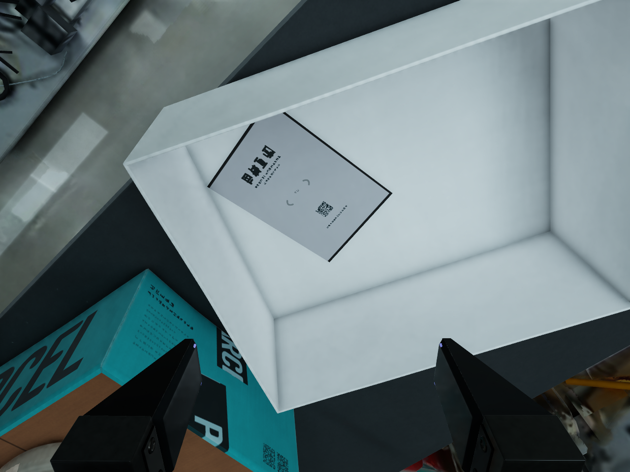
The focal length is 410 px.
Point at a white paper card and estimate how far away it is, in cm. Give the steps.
Position in the image: (283, 168)
Opposite edges: (236, 143), (360, 228)
Apparent span = √((360 - 236)² + (228 - 143)²) = 150 px
Actual span ≈ 16.7 cm
Depth = focal length × actual span / apparent span = 410 × 16.7 / 150 = 45.6 cm
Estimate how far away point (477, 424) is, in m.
0.108
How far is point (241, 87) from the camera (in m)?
0.346
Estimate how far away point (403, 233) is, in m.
0.481
